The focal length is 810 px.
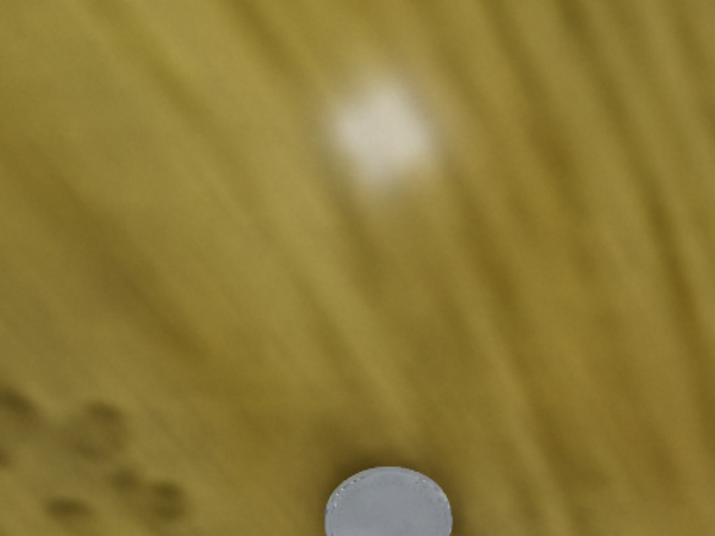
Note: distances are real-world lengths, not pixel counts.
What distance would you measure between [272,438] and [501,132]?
0.055m

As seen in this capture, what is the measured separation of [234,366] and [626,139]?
0.060 metres

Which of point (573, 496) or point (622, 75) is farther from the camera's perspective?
point (573, 496)

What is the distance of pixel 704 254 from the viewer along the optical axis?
0.360ft

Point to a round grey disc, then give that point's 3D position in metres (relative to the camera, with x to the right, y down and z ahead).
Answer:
[398,528], at (0.006, 0.040, 0.123)

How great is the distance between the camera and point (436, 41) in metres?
0.098

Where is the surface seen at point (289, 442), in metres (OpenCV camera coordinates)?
(-0.010, 0.026, 0.119)

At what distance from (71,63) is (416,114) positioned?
0.042 meters

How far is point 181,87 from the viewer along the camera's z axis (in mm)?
99

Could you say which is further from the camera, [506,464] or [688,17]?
[506,464]

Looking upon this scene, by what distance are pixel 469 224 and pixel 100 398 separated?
58mm

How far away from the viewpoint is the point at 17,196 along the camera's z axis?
0.341 ft

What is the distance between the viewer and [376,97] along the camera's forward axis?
3.96 inches

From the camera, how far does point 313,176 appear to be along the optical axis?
0.342 ft

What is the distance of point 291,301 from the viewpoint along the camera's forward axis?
0.111 meters

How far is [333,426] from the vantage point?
119 millimetres

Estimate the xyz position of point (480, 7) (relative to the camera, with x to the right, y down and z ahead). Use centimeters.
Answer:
(1.4, -3.0, 9.7)
